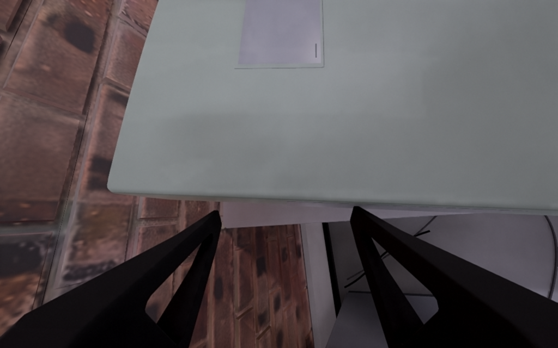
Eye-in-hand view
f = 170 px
Which is nearest the camera out of point column 389, row 200 and point column 437, row 14? point column 389, row 200
Which is nearer to us in this shot, point column 382, row 333 or point column 465, row 198? point column 465, row 198
Quick one: point column 468, row 9 or point column 53, row 321, which is farther out from the camera? point column 468, row 9
